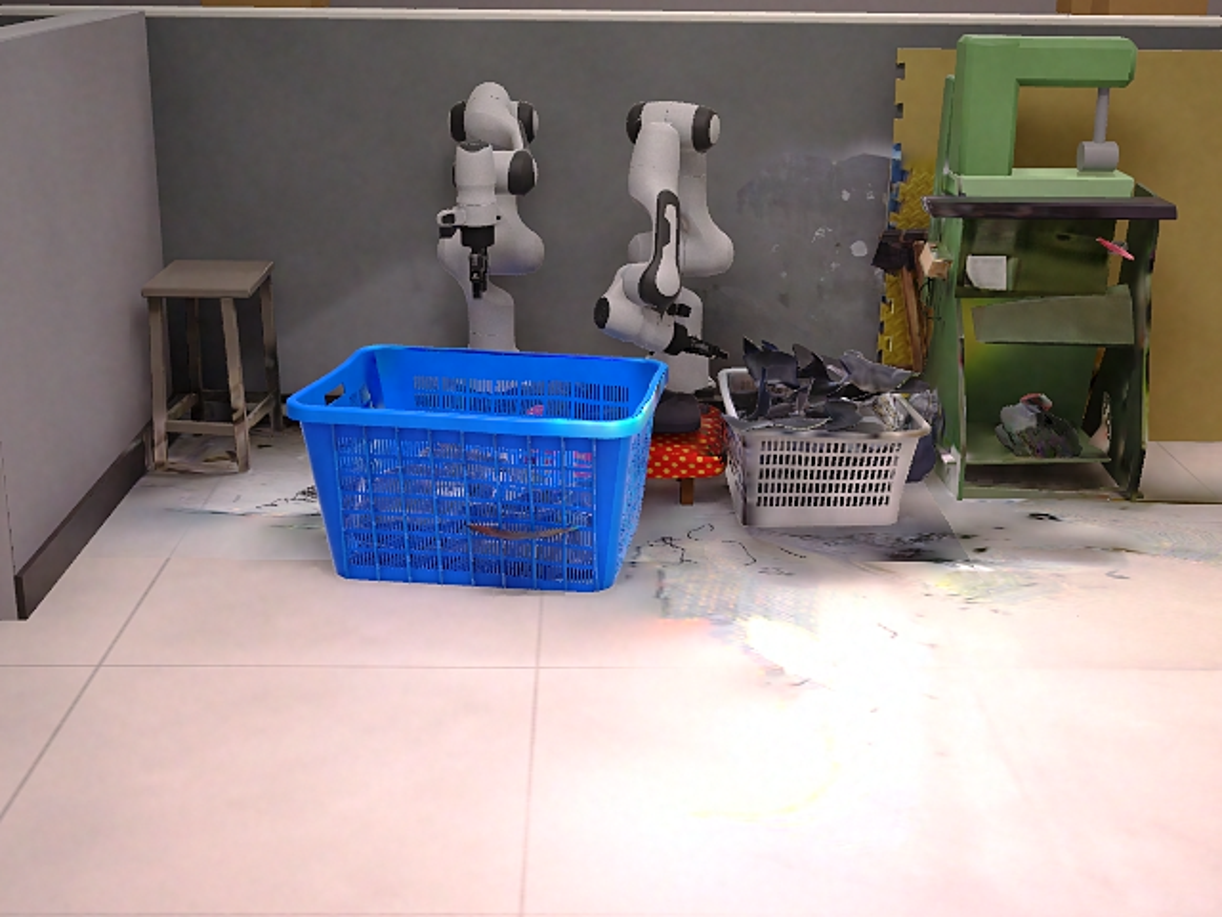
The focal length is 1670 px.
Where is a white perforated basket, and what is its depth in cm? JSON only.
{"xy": [747, 447], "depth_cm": 370.9}
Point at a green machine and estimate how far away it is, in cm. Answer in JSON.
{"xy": [991, 230], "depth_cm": 394.0}
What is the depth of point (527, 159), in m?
3.709
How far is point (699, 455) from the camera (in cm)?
384.7
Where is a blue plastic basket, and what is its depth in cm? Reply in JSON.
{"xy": [382, 388], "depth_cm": 379.2}
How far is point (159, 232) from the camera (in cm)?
429.7
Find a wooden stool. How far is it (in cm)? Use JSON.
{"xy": [228, 283], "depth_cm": 400.3}
